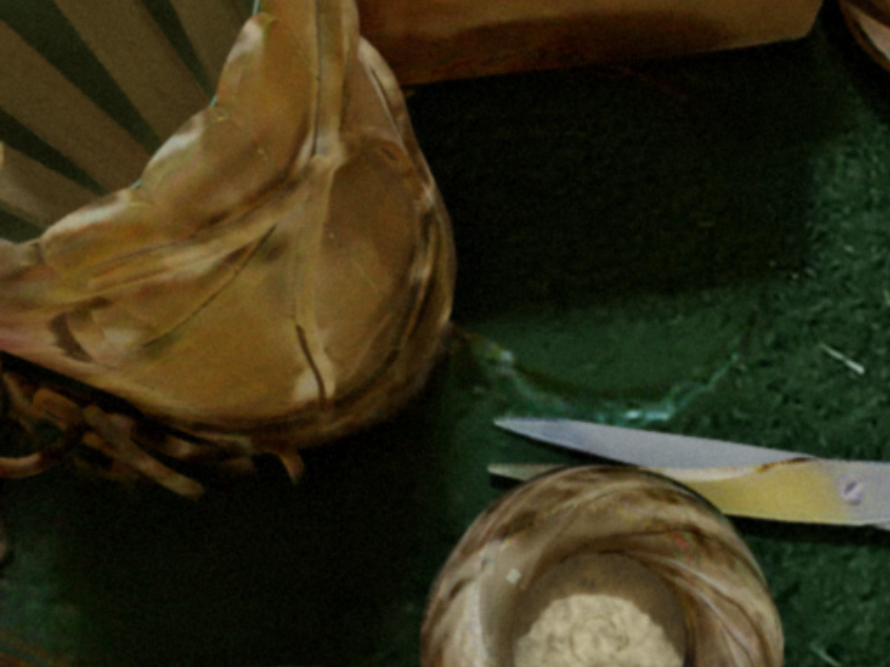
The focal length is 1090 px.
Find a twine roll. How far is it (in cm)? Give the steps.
Pixel: (655, 622)
Edges: (421, 631), (781, 631)
Size in pixels = 781 - 421 = 360 px
Real size ≈ 6.3 cm
Depth = focal length × real size / size in pixels = 1090 × 6.3 / 360 = 19.1 cm
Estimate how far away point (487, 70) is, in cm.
24.4
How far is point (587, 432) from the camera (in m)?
0.22
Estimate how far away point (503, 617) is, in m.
0.19
